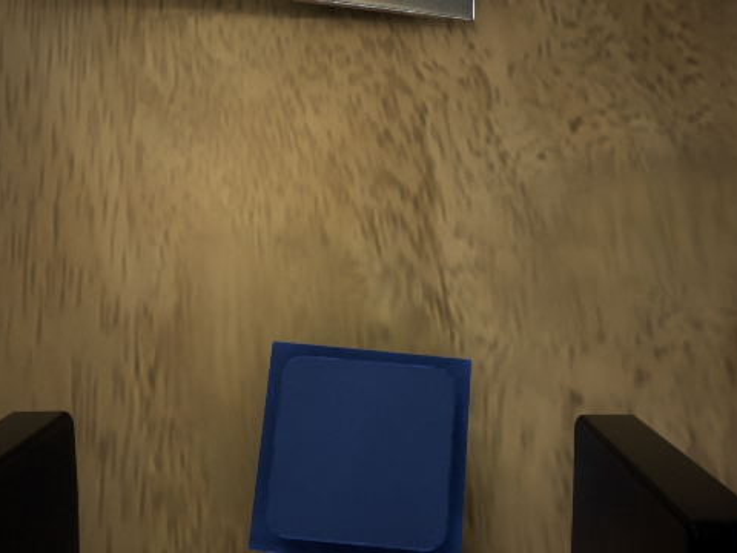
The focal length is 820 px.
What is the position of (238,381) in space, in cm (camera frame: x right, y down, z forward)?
(-2.7, 2.2, 16.9)

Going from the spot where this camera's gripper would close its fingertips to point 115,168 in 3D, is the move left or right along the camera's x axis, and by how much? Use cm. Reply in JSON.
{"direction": "left", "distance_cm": 5.1}

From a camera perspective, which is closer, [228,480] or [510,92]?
[228,480]

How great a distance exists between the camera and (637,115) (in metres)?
0.185

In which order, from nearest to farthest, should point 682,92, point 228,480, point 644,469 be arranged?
1. point 644,469
2. point 228,480
3. point 682,92

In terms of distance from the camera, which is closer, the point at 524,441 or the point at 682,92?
the point at 524,441

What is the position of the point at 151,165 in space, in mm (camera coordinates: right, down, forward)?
(-48, -25, 183)

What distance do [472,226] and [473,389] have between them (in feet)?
0.115

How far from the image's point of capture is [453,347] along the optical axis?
0.171 metres

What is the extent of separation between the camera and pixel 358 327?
0.565 ft

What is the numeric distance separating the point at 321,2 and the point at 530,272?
7.8cm

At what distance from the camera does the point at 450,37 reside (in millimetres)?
190

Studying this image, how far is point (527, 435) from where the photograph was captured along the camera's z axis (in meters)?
0.166

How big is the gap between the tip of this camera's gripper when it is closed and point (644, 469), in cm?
4.4

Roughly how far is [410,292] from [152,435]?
0.198 ft

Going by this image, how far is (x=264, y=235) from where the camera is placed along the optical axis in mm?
178

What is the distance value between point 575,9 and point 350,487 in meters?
0.127

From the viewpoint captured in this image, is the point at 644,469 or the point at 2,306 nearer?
the point at 644,469

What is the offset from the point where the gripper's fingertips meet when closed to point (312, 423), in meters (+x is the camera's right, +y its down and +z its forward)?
(-0.003, -0.005, 0.016)

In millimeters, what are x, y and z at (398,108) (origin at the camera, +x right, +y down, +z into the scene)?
(7, -38, 186)

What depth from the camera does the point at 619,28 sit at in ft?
0.625

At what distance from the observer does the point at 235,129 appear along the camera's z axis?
185 mm

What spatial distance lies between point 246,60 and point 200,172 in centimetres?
2.9

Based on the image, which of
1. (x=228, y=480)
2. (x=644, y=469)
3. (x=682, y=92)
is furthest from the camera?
(x=682, y=92)

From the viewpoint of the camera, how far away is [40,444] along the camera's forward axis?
0.090m

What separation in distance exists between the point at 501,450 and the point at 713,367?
0.154 ft

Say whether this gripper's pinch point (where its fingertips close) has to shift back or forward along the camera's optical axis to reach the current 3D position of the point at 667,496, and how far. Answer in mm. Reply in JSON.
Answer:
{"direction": "back", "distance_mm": 36}
